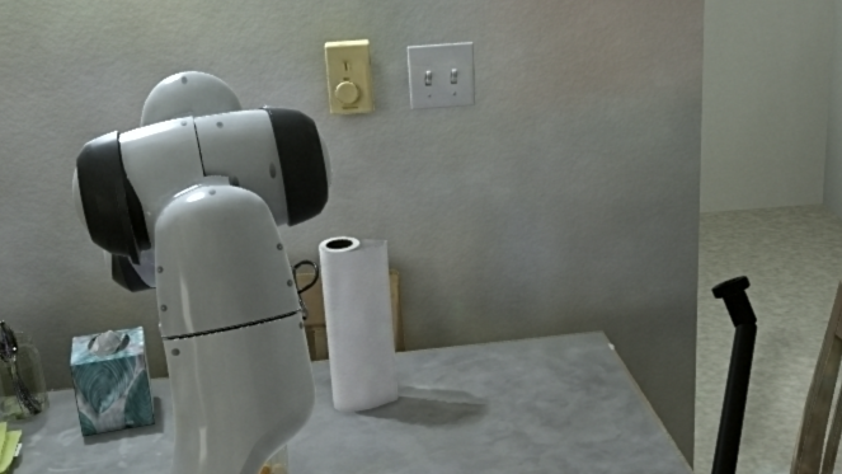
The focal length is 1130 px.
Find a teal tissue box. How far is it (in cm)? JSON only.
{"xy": [103, 404], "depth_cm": 180.4}
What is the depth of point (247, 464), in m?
0.835
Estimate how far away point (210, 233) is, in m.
0.849
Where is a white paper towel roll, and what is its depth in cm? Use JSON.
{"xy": [351, 303], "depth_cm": 177.4}
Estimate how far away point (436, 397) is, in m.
1.864
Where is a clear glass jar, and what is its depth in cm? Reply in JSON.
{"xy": [19, 397], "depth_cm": 184.0}
